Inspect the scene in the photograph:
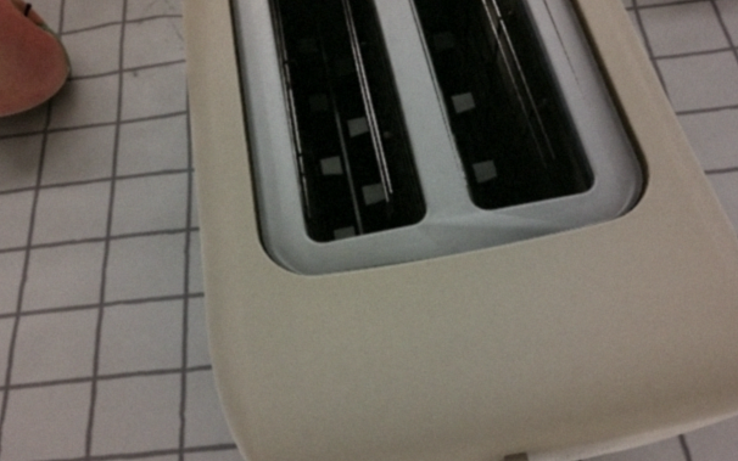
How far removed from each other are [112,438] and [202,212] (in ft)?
0.627

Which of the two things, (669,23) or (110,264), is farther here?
(669,23)

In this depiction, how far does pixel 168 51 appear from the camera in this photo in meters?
0.358

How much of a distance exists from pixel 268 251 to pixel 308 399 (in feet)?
0.119

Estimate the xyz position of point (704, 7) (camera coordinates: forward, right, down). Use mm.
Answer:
(348, 208, -138)

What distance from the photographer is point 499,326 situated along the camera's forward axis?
0.117 meters

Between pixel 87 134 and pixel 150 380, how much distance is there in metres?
0.162

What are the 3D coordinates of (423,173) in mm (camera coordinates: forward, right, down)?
(140, 14, -14)

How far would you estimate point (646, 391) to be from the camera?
0.115 metres

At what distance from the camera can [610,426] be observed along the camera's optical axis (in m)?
0.118

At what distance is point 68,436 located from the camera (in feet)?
0.897

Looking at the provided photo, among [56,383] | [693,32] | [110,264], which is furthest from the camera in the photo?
[693,32]

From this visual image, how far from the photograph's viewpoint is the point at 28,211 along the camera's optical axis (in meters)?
0.324

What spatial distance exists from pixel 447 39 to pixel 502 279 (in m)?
0.134

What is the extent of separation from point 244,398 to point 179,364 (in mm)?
186

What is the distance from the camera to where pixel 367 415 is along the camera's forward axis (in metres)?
0.114

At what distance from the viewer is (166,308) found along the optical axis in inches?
11.63

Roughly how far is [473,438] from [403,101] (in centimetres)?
8.5

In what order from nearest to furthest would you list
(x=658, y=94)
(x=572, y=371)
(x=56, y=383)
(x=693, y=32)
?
(x=572, y=371)
(x=658, y=94)
(x=56, y=383)
(x=693, y=32)

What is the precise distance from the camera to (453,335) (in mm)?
117

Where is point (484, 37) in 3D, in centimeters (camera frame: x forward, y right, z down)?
(21.4, 4.4, -7.4)

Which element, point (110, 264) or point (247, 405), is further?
point (110, 264)

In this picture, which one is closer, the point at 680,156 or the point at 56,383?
the point at 680,156
